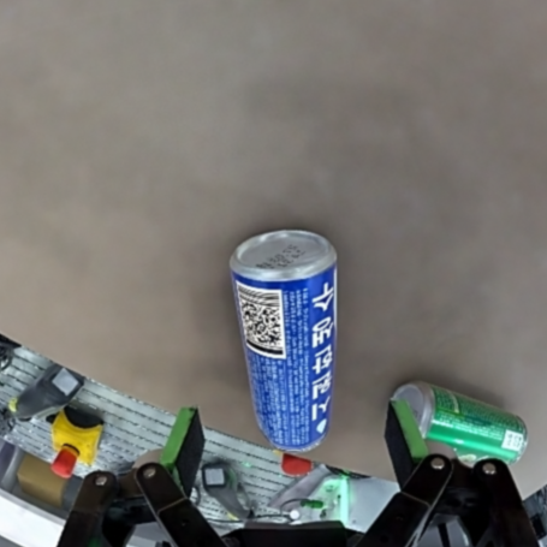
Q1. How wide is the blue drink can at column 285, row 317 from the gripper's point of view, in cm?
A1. 4.8

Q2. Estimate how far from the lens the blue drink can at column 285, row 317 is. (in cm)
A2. 15.8

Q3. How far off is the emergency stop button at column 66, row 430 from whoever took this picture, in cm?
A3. 43.4

